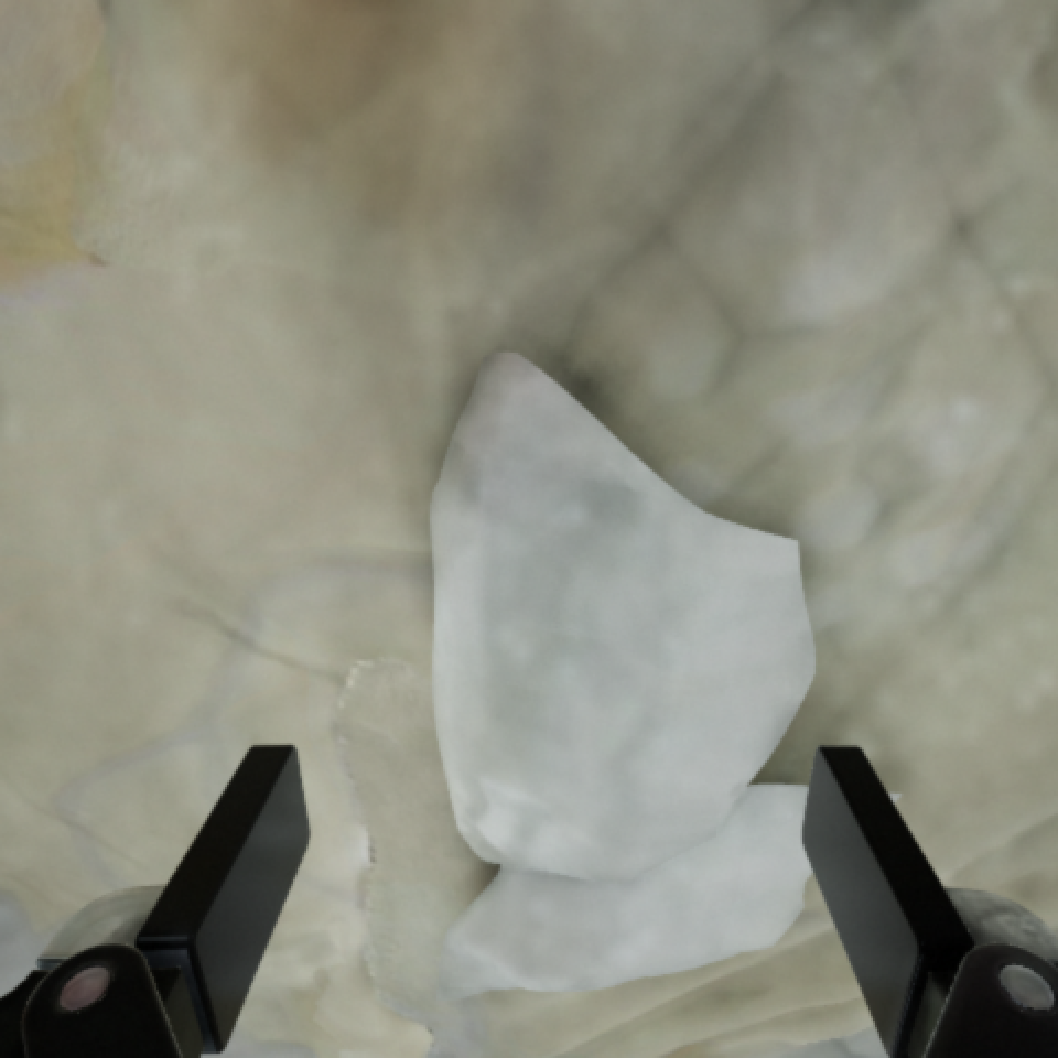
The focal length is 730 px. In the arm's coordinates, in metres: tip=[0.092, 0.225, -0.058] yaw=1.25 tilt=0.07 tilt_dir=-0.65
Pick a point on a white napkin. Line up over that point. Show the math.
White napkin: pixel (613, 761)
Going straight down, the gripper lands at: (555, 687)
Offset right in the picture ≈ 0.012 m
Offset up in the picture ≈ -0.013 m
Picture right, in the arm's axes = (cos(yaw), sin(yaw)) = (cos(1.25), sin(1.25)) = (0.315, 0.949)
Picture up, in the arm's axes = (-sin(yaw), cos(yaw)) = (-0.949, 0.315)
Move = offset right · picture right + offset up · picture up = 0.012 · (0.315, 0.949) + (-0.013) · (-0.949, 0.315) = (0.016, 0.007) m
Target = tip + move = (0.092, 0.225) + (0.016, 0.007) = (0.108, 0.232) m
Length of the move = √(0.016² + 0.007²) = 0.017 m
Lined up to begin with (within 0.02 m)? 0.017 < 0.02, so yes
